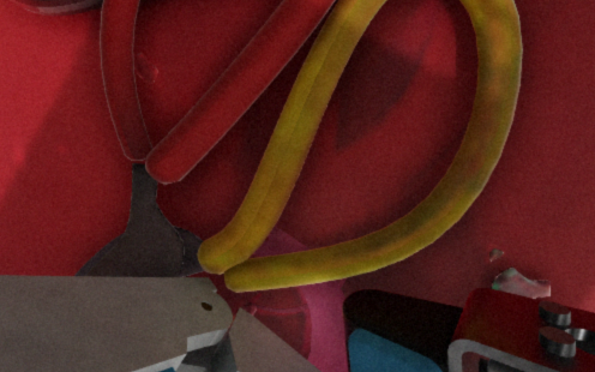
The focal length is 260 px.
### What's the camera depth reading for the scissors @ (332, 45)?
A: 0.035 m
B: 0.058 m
B: 0.058 m

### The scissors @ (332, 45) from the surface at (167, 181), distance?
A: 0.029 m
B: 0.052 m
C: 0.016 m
B: 0.052 m

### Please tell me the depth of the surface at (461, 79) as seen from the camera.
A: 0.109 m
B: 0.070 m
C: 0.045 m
B: 0.070 m

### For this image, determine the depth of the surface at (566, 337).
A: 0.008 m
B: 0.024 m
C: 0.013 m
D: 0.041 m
D: 0.041 m

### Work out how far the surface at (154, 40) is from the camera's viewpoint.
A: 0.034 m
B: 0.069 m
B: 0.069 m

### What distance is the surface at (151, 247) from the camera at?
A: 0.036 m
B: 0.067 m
B: 0.067 m

